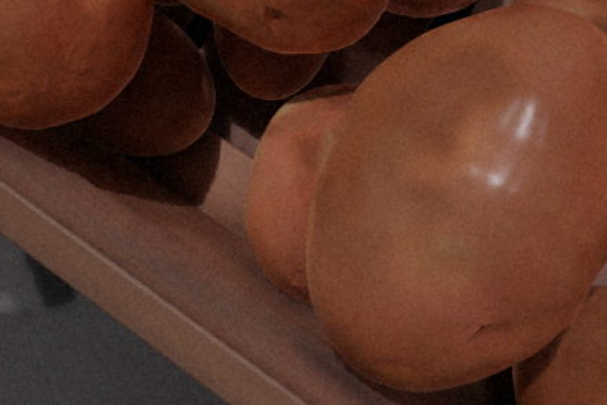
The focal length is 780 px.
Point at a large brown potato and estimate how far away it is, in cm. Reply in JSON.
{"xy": [466, 283], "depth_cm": 13.7}
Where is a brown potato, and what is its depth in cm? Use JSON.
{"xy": [40, 15], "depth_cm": 16.3}
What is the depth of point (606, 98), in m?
0.14
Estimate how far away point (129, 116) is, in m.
0.23
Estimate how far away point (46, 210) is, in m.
0.14
